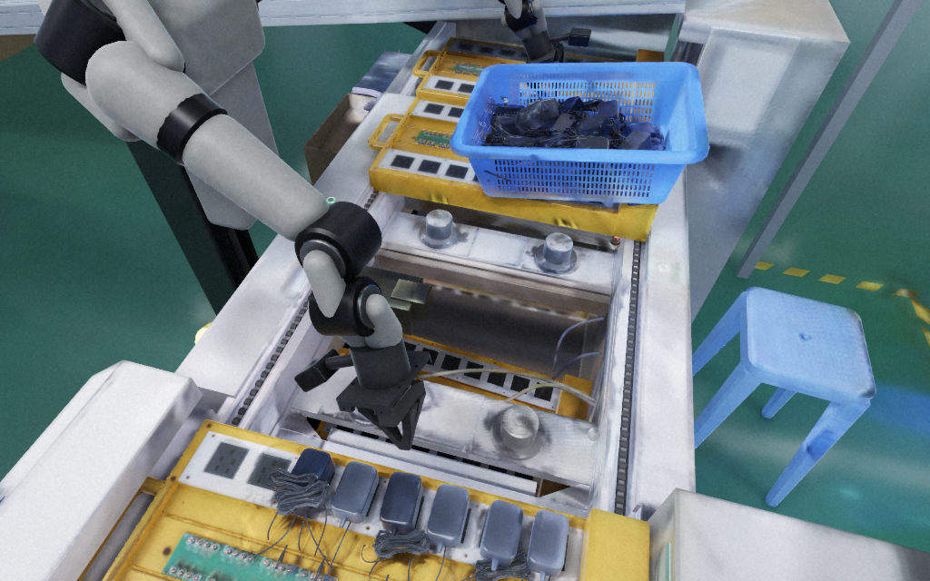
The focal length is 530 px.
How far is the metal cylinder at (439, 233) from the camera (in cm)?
111.4
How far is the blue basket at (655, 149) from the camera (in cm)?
87.0
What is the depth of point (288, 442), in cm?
66.8
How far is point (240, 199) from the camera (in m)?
0.465
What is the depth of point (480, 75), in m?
1.077
